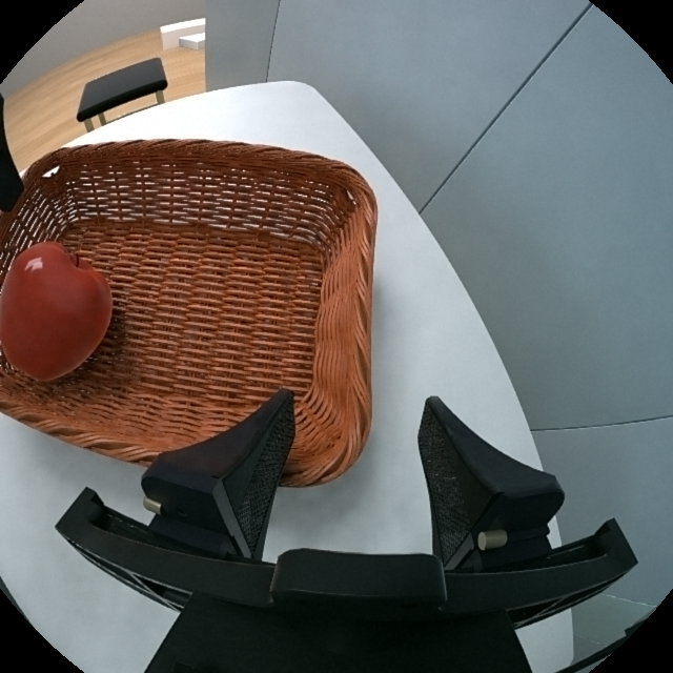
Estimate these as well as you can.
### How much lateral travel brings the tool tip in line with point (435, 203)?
Right 4 inches

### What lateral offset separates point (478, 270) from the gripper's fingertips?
Right 6 inches

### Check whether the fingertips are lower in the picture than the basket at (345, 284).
Yes

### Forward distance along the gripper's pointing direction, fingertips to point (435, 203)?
12 inches

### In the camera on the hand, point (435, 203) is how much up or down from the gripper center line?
Up 5 inches

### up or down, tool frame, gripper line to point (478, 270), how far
Up 1 inch

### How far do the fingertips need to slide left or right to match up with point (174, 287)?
Left 5 inches

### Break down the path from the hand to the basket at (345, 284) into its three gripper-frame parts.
Left 0 inches, up 2 inches and forward 3 inches

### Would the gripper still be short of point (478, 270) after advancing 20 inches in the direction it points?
No

